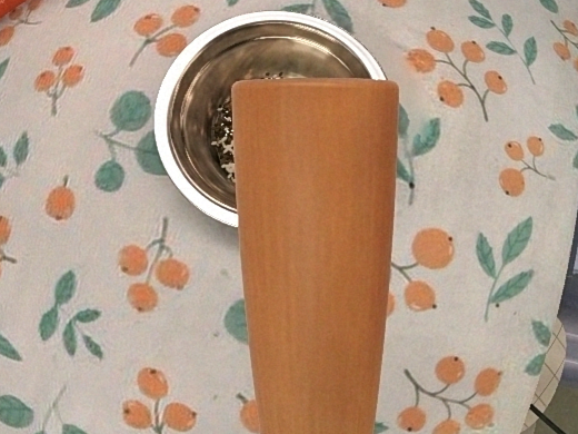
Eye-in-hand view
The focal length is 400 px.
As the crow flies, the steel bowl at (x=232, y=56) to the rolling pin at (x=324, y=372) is 22 centimeters.
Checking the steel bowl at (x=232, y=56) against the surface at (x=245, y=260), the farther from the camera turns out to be the steel bowl at (x=232, y=56).
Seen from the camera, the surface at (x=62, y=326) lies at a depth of 24 centimeters.
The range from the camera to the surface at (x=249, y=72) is 25 centimeters.
